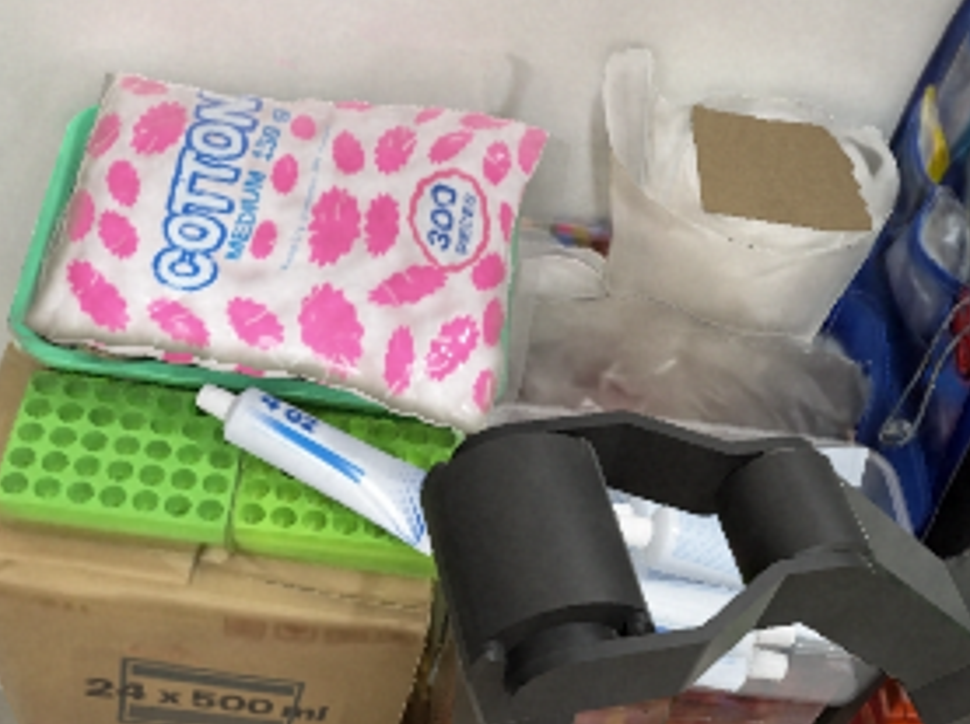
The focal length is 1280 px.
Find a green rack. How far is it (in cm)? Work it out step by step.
Pixel: (57, 484)
Endpoints: (7, 447), (241, 480)
Span in pixels = √((241 - 7)² + (480 - 447)²) = 236 px
True span ≈ 14.3 cm
Distance = focal length × true span / span in pixels = 1280 × 14.3 / 236 = 77.6 cm
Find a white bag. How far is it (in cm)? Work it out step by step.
Pixel: (761, 257)
Endpoints: (609, 167), (871, 250)
Span in pixels = √((871 - 609)² + (250 - 167)²) = 275 px
True span ≈ 17.4 cm
Distance = focal length × true span / span in pixels = 1280 × 17.4 / 275 = 81.0 cm
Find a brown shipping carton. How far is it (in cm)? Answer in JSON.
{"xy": [295, 683], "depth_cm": 88.0}
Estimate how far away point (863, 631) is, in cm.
43.5
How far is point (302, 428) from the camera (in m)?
0.778
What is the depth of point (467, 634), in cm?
35.8
